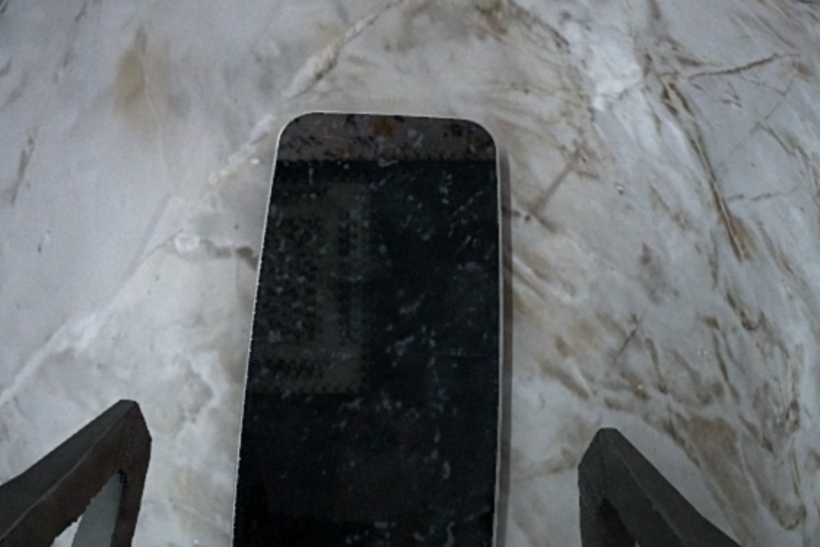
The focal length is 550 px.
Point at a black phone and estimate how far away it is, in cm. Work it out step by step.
Location: (327, 406)
Endpoints: (246, 348), (501, 364)
Span in the image = √((501 − 246)² + (364 − 348)²) = 256 px
Physical span ≈ 7.1 cm
Depth = focal length × physical span ÷ span in the image = 550 × 7.1 ÷ 256 = 15.3 cm
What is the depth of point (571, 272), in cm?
16.6
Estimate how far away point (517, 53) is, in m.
0.199
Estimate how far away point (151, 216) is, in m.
0.173
